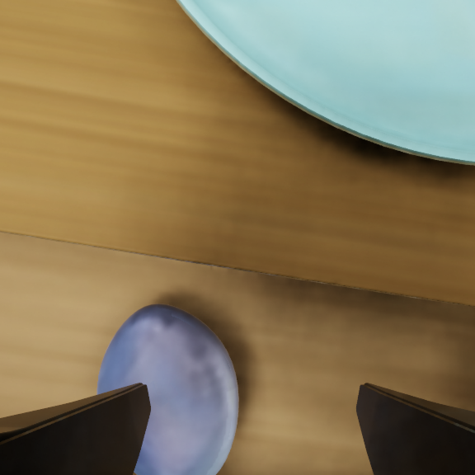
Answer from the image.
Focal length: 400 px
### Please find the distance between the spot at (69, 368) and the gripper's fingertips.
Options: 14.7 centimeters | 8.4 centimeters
14.7 centimeters

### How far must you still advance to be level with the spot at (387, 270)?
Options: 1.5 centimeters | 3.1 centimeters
3.1 centimeters

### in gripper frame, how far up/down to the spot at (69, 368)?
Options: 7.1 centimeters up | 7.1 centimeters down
7.1 centimeters down

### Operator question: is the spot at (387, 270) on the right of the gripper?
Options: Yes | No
Yes

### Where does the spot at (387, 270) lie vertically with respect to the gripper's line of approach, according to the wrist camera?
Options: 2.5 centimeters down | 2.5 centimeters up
2.5 centimeters up

